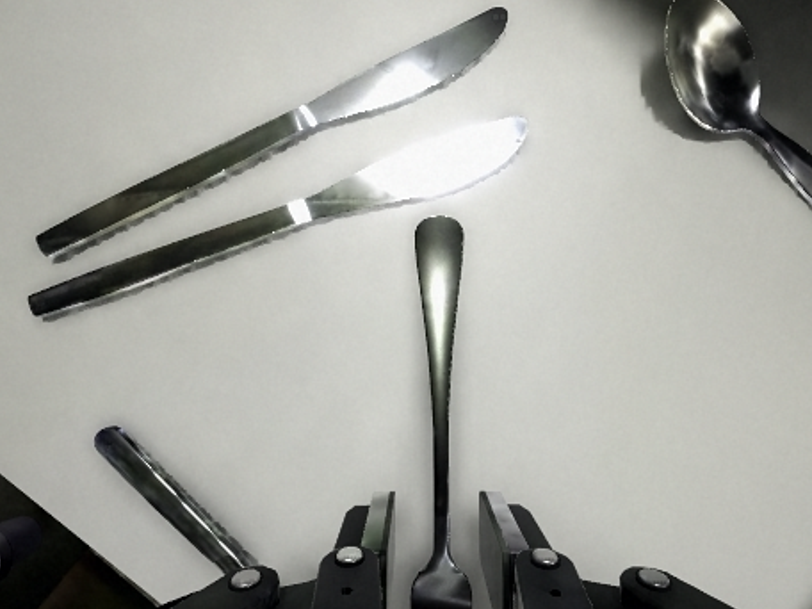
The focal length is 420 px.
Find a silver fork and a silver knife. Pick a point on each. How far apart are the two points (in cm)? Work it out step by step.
Silver fork: pixel (438, 584), depth ≈ 16.4 cm
Silver knife: pixel (114, 209), depth ≈ 17.0 cm
Difference across the image ≈ 19.9 cm
Depth difference = 17.0 − 16.4 = 0.6 cm
Total distance = √(difference across the image² + depth difference²) = √(19.9² + 0.6²) = 19.9 cm
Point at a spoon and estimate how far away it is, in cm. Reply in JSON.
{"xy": [716, 63], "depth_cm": 17.0}
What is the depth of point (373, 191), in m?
0.171
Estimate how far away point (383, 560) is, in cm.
9.2
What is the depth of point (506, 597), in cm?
9.3
